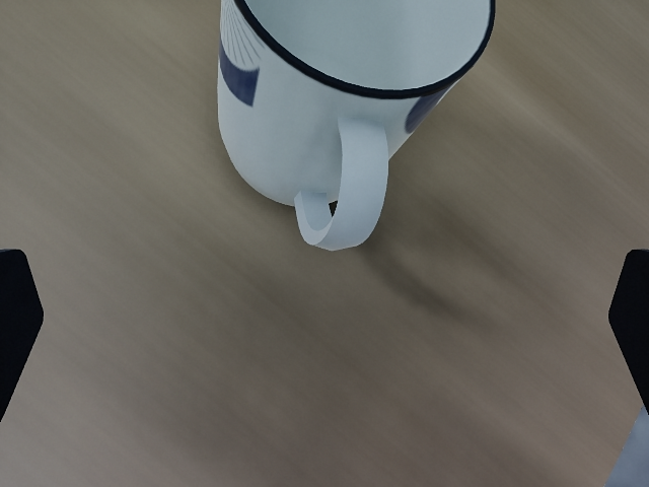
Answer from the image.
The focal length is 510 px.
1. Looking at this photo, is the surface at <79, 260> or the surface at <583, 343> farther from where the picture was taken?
the surface at <583, 343>
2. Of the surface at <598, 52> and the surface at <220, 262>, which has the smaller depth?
the surface at <220, 262>
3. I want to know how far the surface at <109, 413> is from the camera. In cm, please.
17.8 centimetres
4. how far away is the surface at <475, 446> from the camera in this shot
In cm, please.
21.0 centimetres
